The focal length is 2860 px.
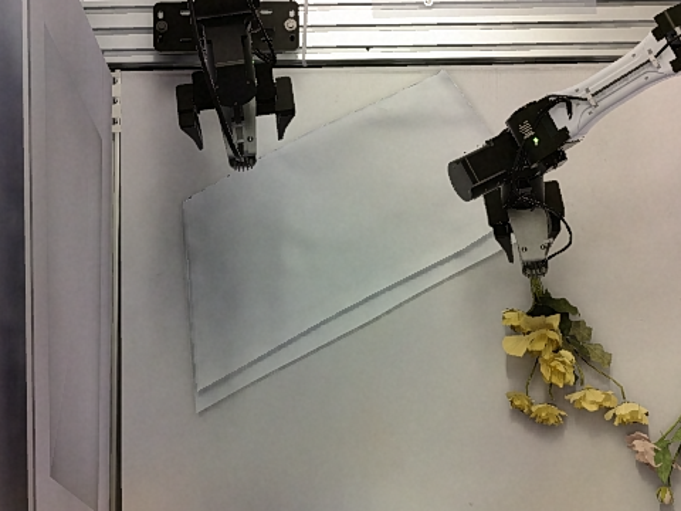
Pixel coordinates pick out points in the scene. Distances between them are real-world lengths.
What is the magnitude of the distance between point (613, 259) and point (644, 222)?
67mm

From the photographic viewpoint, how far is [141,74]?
12.918ft

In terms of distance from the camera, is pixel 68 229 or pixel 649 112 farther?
pixel 649 112

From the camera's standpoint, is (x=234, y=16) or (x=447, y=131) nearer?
(x=234, y=16)

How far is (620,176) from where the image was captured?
12.862 feet

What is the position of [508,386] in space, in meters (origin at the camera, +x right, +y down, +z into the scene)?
(0.228, 0.178, 3.877)

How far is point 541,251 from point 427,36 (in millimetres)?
405

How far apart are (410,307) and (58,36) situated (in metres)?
0.825

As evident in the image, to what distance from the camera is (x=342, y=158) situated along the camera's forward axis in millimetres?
3918

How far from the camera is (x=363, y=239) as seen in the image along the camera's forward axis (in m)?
3.900

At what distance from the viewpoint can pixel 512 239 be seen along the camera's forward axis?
12.808ft

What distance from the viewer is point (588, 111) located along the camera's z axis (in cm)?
359.0

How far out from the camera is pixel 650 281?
12.792ft

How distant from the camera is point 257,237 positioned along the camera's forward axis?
390.0 centimetres

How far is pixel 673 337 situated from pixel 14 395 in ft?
3.531

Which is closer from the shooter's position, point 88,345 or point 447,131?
point 88,345

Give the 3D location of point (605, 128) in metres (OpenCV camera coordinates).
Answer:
(0.364, -0.175, 3.930)
